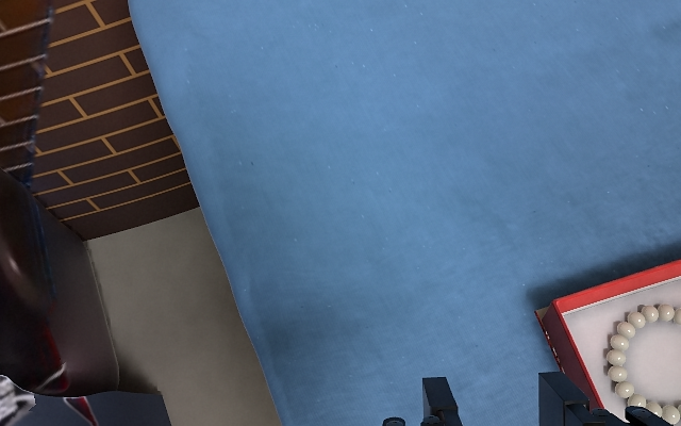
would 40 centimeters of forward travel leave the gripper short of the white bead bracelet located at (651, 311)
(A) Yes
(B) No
B
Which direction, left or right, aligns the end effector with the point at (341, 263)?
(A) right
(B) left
B
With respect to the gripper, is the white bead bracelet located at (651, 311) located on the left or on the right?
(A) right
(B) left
A
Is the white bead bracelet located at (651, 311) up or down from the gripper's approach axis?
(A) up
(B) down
B
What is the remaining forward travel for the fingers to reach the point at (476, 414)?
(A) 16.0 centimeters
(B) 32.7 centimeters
A
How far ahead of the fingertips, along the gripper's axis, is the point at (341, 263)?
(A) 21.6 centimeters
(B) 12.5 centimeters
A
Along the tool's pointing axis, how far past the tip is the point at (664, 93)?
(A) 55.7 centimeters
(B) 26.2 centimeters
B
